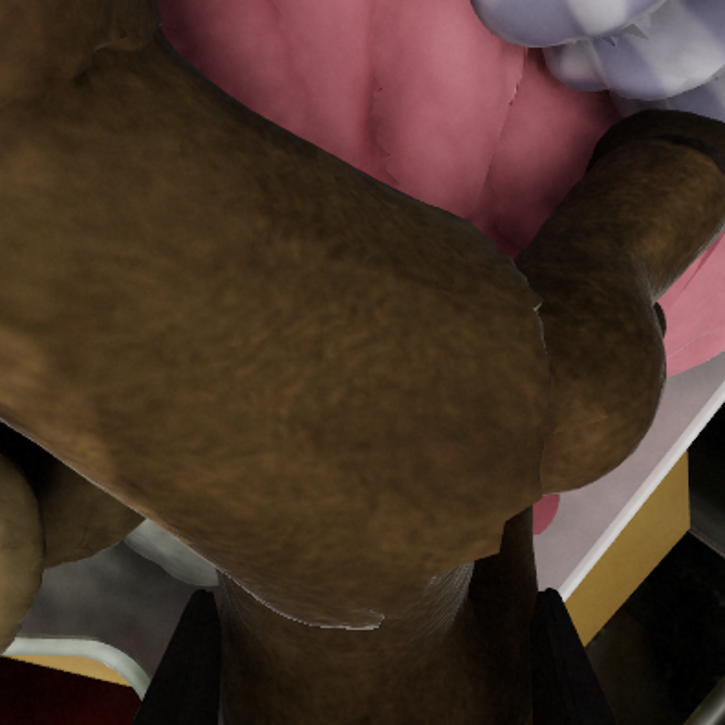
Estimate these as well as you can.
Question: I need the actual distance from point (475, 233) to point (350, 194), not the on-screen one.
Answer: 20 mm

Question: Depth comparison between point (696, 511) and point (332, 562): which is farther?
Answer: point (696, 511)

Question: If you stretched a string from point (497, 614) straight to point (696, 511), how long would it be?
Answer: 1154 mm

